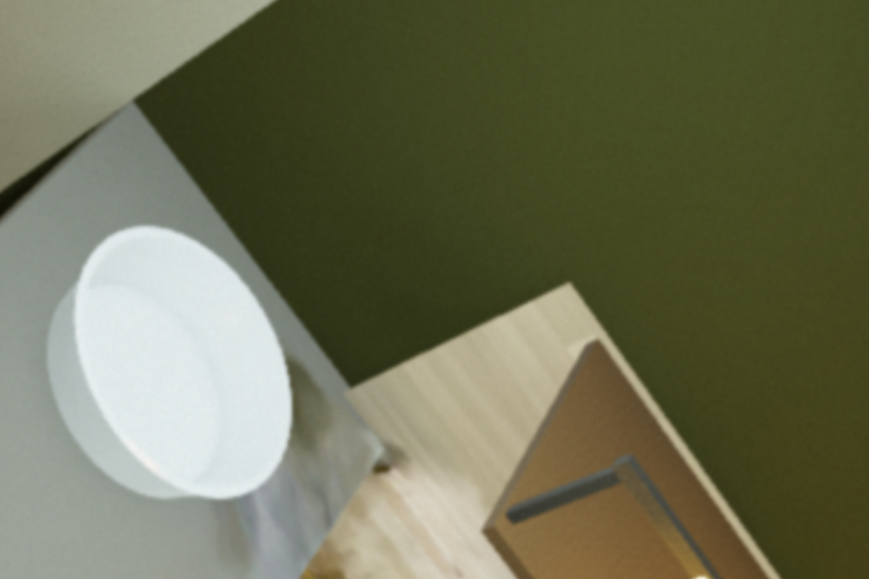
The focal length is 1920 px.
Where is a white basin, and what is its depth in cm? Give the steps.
Location: (161, 377)
Edges: (77, 281), (270, 474)
Span in the image = √((270 - 77)² + (474 - 281)²) = 273 px
Physical span ≈ 31.5 cm
Distance = focal length × physical span / span in the image = 1920 × 31.5 / 273 = 221.5 cm
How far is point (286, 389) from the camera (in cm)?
224.3
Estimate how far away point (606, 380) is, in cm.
225.9
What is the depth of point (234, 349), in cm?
227.3
